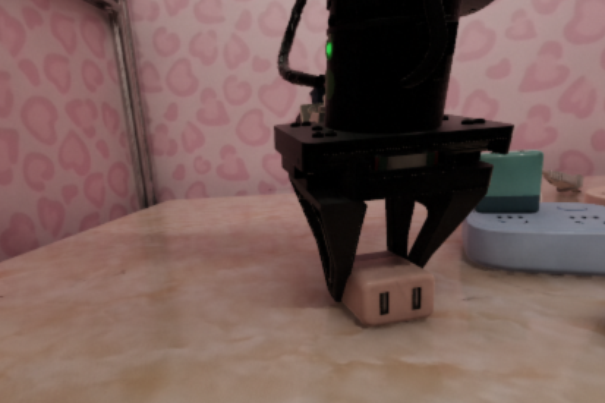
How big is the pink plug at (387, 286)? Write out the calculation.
Physical size ≈ 4.8 cm
Opposite edges: (343, 293), (434, 280)
Apparent size = √((434 - 343)² + (293 - 280)²) = 92 px
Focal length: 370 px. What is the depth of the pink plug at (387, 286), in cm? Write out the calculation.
Depth = focal length × physical size / apparent size = 370 × 4.8 / 92 = 19.3 cm
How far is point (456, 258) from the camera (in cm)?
28.3
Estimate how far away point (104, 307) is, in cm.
25.2
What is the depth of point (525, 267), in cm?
23.9
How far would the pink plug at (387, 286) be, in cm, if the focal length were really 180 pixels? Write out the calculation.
Depth = focal length × physical size / apparent size = 180 × 4.8 / 92 = 9.4 cm
